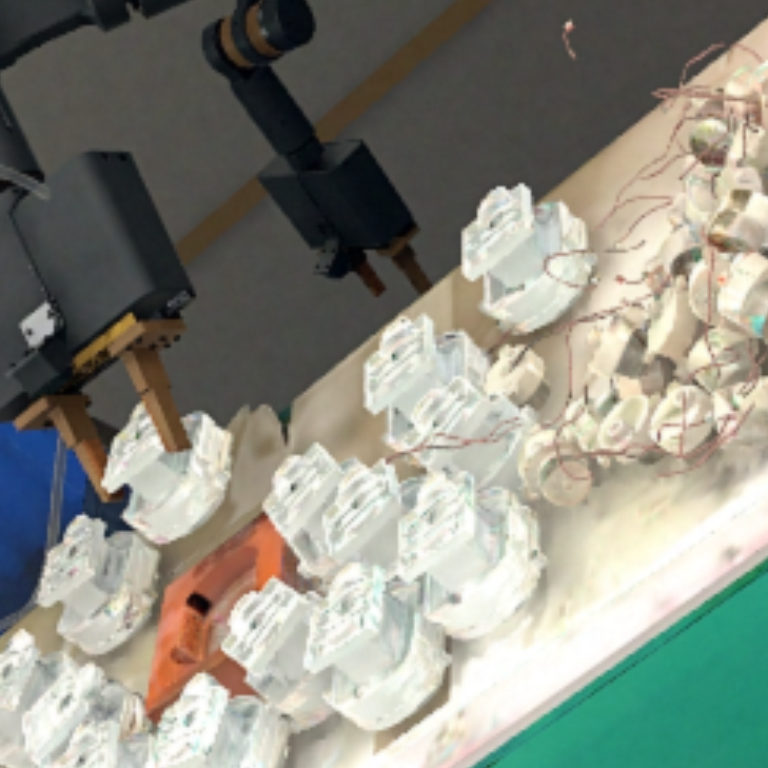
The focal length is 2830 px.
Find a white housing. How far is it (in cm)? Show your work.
Position in the image: (197, 472)
Edges: (130, 524), (207, 414)
Size in the image = √((207 - 130)² + (524 - 414)²) = 134 px
Physical size ≈ 7.2 cm
Depth = focal length · physical size / size in the image = 2830 · 7.2 / 134 = 152.1 cm
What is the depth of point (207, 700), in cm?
139.8
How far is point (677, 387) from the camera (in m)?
1.296
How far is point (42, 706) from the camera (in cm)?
154.2
